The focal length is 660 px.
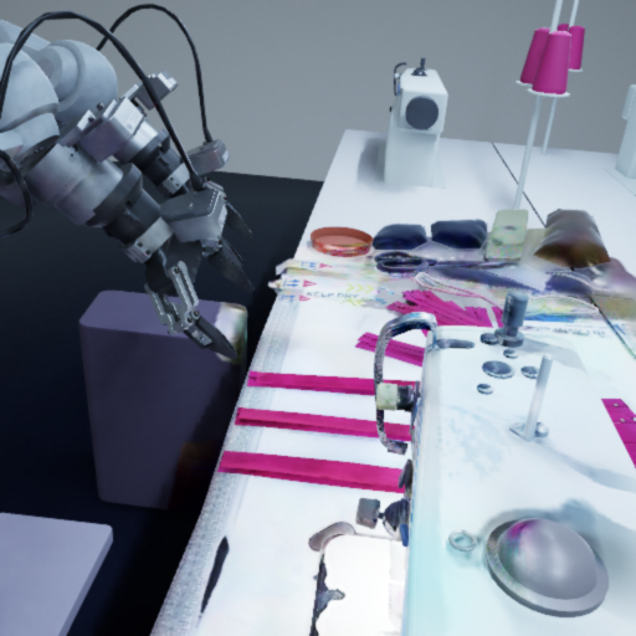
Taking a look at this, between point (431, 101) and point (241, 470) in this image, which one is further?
point (431, 101)

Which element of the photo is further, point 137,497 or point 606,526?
point 137,497

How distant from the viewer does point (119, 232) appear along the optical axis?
1.926 feet

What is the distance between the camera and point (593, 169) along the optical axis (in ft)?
6.50

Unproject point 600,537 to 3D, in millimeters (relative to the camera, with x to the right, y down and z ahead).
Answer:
(111, 86, 261)

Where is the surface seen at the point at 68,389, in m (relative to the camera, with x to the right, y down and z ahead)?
(-0.786, 0.226, 2.099)

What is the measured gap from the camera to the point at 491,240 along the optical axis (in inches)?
47.68

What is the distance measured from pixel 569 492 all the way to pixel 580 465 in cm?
2.3

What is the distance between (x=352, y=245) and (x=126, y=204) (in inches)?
27.37

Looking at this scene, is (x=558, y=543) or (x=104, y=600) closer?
(x=558, y=543)

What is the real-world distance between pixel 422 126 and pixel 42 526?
1110 mm

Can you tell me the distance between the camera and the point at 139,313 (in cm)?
148.8

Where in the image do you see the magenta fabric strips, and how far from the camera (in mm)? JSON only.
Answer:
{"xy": [333, 471], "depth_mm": 640}

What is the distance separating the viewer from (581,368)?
38.8 centimetres

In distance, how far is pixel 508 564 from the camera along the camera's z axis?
237 millimetres

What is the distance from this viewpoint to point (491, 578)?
0.24 meters

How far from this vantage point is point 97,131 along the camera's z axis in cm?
51.9

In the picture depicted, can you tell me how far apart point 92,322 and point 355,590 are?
1.07 meters
